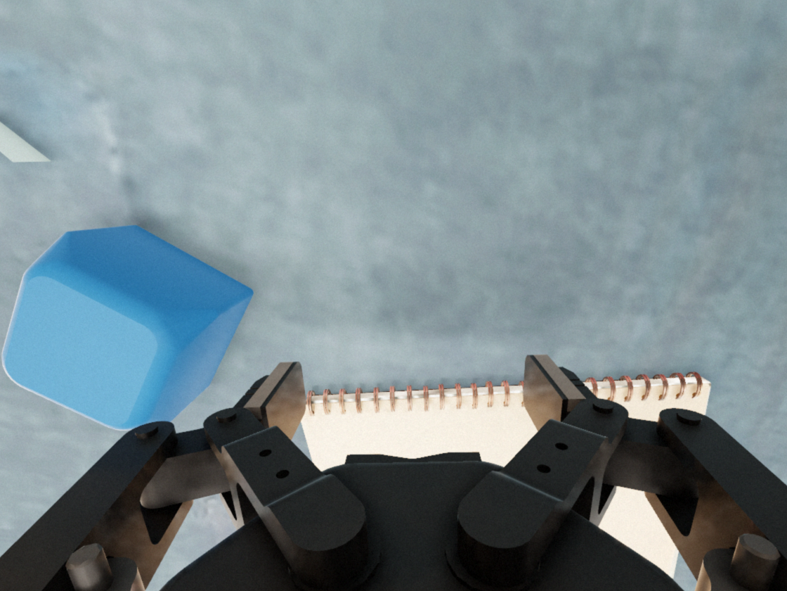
How far sideways must you move the gripper to be aligned with the bent pale strip at 8,143, in cm? left: 16.9 centimetres
How far sideways must you move the gripper to be aligned with the point at 646,393, in cm? right: 11.6 centimetres
How far sideways must you move the gripper to be aligned with the point at 640,415, in cm? right: 11.8 centimetres
How far sideways must you move the gripper to be aligned with the point at 368,437, in cm? left: 2.3 centimetres
vertical offset, wrist-cam image, gripper line to the bent pale strip at 8,143
Answer in cm. up: 8.9 centimetres
What's the forward offset of the bent pale strip at 8,143 from the fingertips along the tool axis, in cm? 3.2 centimetres
How far is the point at 646,393 displaced vertically from the end effector's aim, in the end effector frame, in cm? down: 2.5 centimetres
